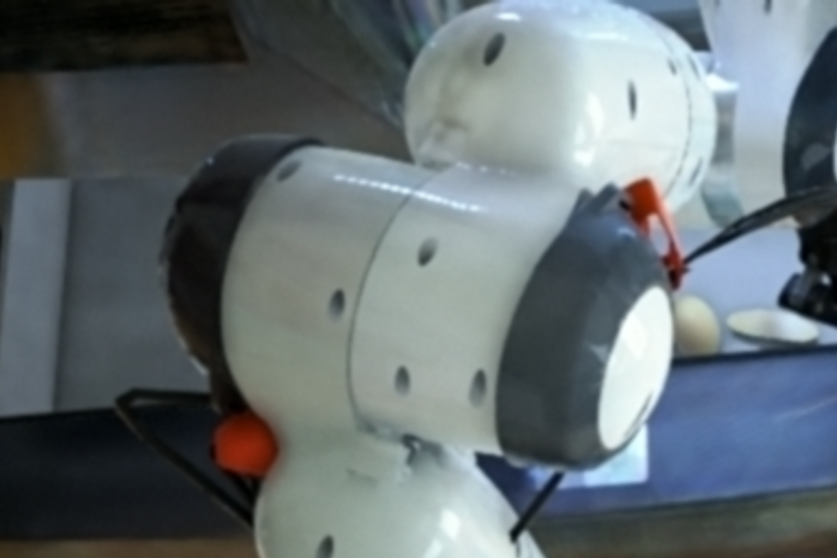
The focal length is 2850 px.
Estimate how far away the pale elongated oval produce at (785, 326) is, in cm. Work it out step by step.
Actual span: about 6.5 cm
Edge pixels: (728, 319), (817, 330)
Span in pixels = sqrt((817 - 728)^2 + (330 - 319)^2) = 90 px
Distance = focal length * actual span / span in pixels = 2850 * 6.5 / 90 = 205.8 cm
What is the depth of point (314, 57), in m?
1.818
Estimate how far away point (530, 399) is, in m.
1.116
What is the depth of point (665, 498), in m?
1.788
